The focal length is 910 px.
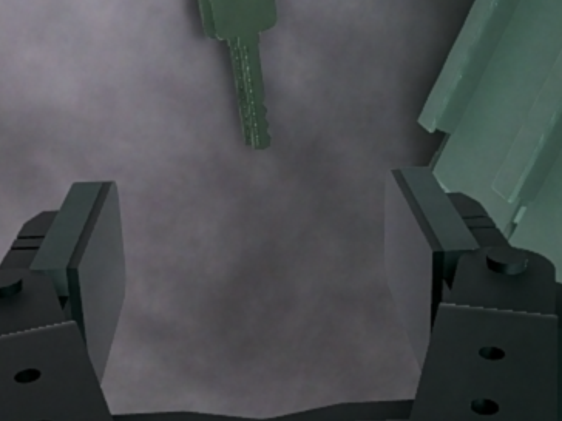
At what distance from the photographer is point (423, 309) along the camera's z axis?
13.1 cm

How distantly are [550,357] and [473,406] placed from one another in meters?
0.011

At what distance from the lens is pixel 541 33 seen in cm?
27.9

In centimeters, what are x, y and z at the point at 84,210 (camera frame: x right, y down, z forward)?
(-3.0, 0.0, 14.0)

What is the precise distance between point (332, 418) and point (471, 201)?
0.225 feet

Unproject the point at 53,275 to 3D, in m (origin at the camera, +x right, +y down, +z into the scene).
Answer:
(-0.030, 0.009, 0.121)

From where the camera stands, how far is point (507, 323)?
0.093 meters

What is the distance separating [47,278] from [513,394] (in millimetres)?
62

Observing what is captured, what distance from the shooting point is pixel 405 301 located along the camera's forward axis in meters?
0.146

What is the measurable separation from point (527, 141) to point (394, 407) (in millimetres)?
169

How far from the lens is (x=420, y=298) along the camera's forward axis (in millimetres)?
133

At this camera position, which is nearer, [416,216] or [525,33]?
[416,216]

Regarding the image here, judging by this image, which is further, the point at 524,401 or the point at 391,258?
the point at 391,258

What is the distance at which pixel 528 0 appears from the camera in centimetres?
29.1

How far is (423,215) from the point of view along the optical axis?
0.134 metres

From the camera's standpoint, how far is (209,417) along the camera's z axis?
91 millimetres

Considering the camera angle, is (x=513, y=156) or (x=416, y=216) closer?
(x=416, y=216)
